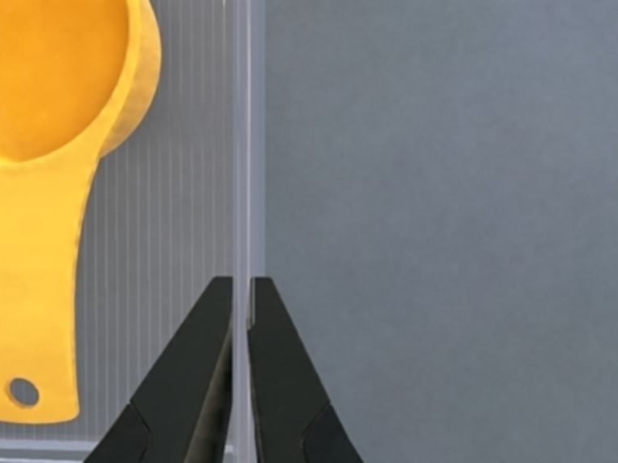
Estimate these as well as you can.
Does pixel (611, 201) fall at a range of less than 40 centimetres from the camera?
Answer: Yes.
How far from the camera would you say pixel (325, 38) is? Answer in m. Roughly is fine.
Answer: Somewhere near 0.23 metres.
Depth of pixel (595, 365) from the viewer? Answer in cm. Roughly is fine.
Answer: It's 23 centimetres away.
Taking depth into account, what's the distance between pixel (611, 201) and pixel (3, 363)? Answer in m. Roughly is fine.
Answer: approx 0.18 metres
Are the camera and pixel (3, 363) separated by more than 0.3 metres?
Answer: No.
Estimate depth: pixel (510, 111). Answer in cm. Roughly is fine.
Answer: Roughly 23 centimetres from the viewpoint.
